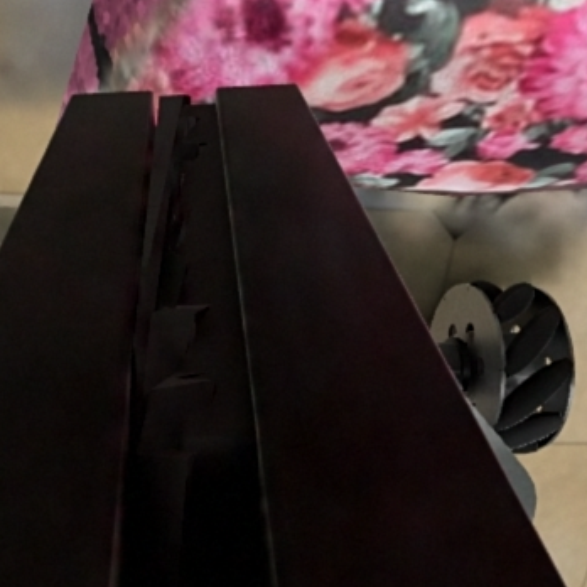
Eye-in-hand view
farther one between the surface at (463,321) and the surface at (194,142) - The surface at (463,321).
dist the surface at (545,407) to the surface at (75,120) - 1019 mm.
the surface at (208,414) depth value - 37 mm.
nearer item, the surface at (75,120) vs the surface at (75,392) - The surface at (75,392).
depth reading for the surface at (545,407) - 1042 mm.
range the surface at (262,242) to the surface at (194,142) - 19 mm.
